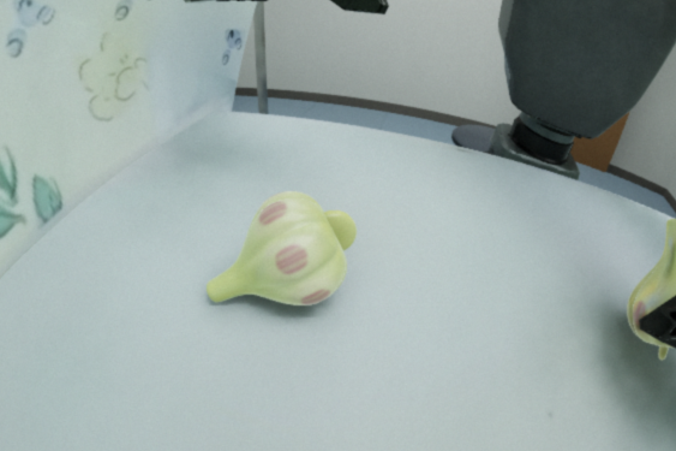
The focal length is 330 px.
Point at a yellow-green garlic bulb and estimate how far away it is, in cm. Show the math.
Pixel: (288, 229)
Edges: (247, 234), (332, 293)
Apparent span = sqrt((332 - 247)**2 + (293 - 234)**2) = 103 px
True span ~ 5.0 cm
Depth = focal length * true span / apparent span = 330 * 5.0 / 103 = 16.0 cm
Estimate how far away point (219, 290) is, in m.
0.171
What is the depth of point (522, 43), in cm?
25.6
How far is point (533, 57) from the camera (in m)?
0.258
